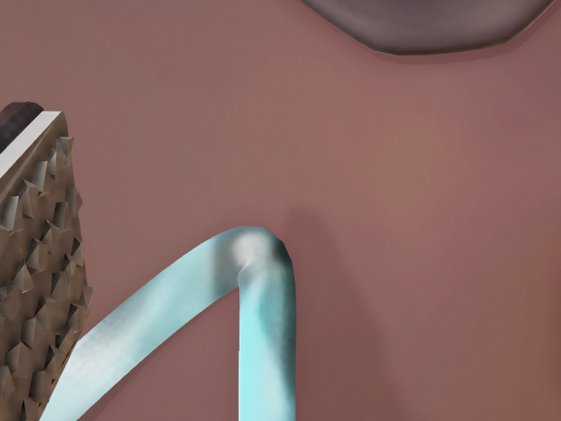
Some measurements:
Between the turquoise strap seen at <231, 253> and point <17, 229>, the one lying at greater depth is the turquoise strap seen at <231, 253>.
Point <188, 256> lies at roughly 168 mm from the camera.
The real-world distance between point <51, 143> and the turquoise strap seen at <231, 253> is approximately 84 mm.
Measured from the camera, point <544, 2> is 162 mm away.
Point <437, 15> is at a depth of 159 mm.
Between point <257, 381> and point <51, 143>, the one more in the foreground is point <51, 143>.
